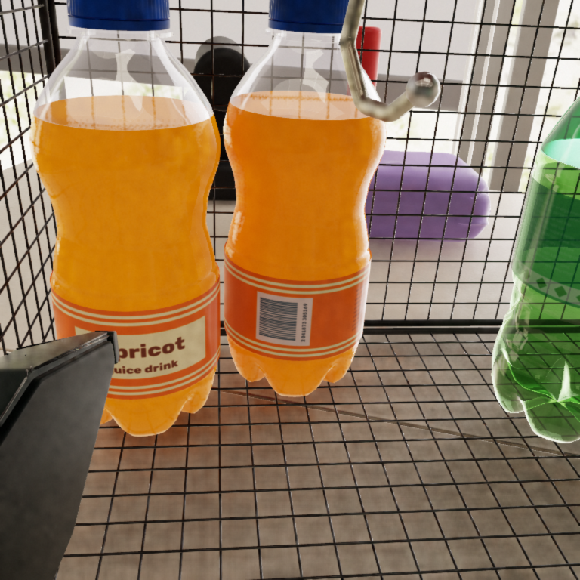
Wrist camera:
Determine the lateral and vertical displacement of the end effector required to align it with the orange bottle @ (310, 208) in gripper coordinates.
left 0.6 cm / down 2.4 cm
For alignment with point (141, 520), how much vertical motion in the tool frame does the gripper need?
down 11.8 cm
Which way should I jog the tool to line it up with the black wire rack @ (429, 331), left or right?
right
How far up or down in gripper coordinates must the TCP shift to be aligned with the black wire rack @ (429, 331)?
down 12.1 cm
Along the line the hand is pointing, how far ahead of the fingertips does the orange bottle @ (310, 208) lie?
13.1 cm
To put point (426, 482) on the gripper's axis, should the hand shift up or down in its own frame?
down
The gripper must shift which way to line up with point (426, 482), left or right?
right
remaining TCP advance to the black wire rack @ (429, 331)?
19.9 cm
